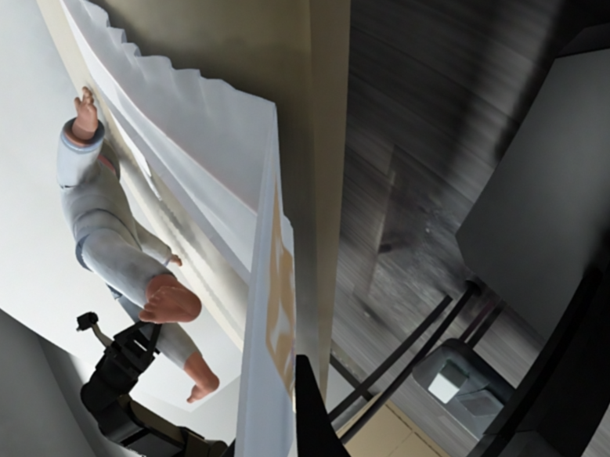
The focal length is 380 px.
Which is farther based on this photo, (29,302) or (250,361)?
(29,302)

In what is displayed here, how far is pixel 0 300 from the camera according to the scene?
863mm

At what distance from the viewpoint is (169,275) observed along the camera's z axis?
0.359 metres

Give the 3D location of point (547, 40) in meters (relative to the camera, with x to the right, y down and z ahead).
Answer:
(0.481, -0.365, 0.569)

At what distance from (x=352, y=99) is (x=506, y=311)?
899 mm

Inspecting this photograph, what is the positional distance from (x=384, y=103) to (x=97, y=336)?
3.166 ft

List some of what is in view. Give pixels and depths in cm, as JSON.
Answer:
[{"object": "baby doll", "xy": [94, 228], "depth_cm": 43.3}, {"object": "dark flat slab", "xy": [486, 407], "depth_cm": 80.3}, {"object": "white rectangular block", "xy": [446, 391], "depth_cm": 84.9}, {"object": "white disposable diaper", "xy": [232, 168], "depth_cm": 8.7}]

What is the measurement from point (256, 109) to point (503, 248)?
767 mm

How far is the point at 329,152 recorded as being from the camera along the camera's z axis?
85 mm

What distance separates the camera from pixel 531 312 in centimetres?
73.3

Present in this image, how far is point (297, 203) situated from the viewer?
0.299 ft

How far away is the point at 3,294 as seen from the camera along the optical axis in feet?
2.829

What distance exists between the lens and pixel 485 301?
124.3 cm

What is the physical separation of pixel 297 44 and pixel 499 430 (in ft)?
1.740

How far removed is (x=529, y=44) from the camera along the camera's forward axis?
609mm

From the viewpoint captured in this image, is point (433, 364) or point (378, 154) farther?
point (378, 154)

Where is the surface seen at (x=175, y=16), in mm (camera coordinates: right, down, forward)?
(-33, -53, 81)

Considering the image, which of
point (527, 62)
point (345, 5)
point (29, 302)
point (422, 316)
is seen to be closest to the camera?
point (345, 5)
